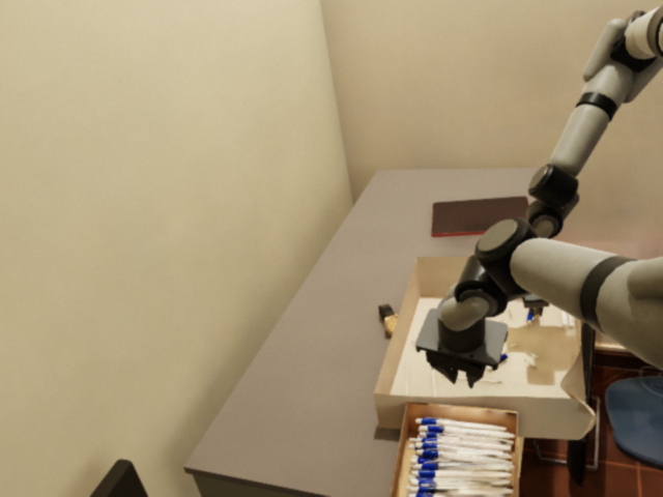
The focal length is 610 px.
Prompt: What's the difference between how far the point at column 390, row 413 is and how far the point at column 27, row 250 is from the camera?
Response: 19.3 centimetres

Prompt: distance from camera to the finished pen near column 444, row 422?
Response: 95.5 centimetres

Prompt: What's the distance from my viewpoint to the point at column 272, row 430?
Response: 105.7 centimetres

Prompt: The point at column 441, row 392 and the point at column 580, row 443: which is further from the camera?
Response: the point at column 580, row 443

